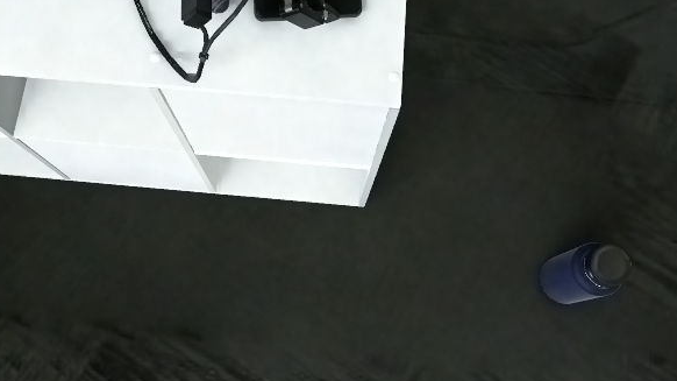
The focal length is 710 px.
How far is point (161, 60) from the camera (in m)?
0.89
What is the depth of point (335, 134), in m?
1.01
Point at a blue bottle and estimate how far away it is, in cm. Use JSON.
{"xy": [607, 262], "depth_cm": 117.1}
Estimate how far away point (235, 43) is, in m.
0.90
